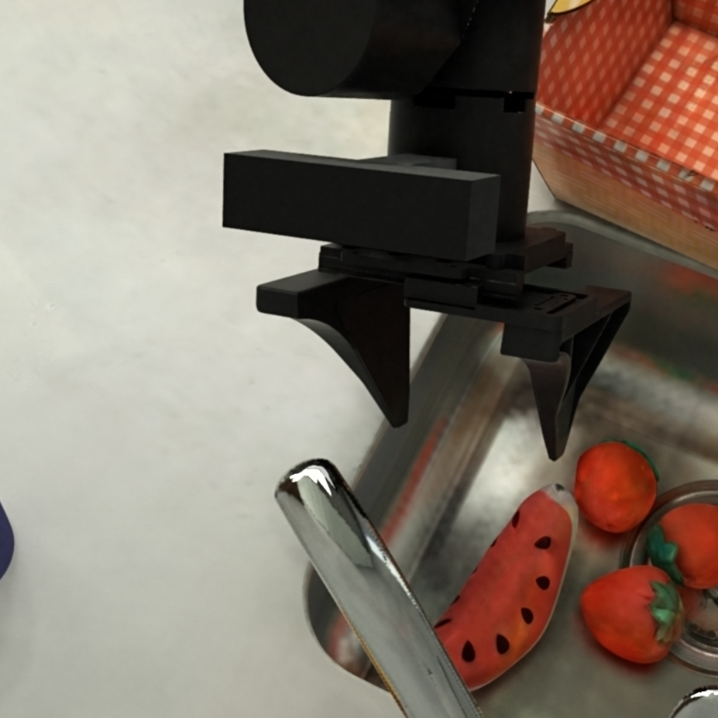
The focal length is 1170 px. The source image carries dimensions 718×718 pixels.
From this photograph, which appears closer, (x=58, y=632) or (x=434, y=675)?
(x=434, y=675)

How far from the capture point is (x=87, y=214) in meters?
0.652

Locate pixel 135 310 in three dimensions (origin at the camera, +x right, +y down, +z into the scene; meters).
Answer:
(-0.118, -0.025, 0.624)

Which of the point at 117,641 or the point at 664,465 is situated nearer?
the point at 117,641

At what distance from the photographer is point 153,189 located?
654mm

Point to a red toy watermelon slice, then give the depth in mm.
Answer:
(530, 555), 649 mm

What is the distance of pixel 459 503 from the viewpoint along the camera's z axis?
2.340ft

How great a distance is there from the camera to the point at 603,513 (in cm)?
66.8

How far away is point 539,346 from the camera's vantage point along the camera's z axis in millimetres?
408

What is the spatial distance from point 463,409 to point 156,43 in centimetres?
28.7

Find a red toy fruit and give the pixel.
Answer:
(619, 492)

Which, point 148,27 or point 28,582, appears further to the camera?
point 148,27

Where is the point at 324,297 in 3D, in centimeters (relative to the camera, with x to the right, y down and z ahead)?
(-1.4, -2.4, 46.9)

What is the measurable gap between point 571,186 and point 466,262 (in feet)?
0.612

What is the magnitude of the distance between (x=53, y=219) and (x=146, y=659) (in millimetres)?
251

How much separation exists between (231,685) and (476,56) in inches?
11.80

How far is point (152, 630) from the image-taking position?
0.551 meters

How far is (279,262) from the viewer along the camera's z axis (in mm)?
626

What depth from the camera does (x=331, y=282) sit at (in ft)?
1.555

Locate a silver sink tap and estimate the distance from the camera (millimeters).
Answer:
(420, 695), 409 millimeters

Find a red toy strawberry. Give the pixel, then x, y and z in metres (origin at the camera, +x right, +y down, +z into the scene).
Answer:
(690, 553), at (0.188, 0.110, 0.655)
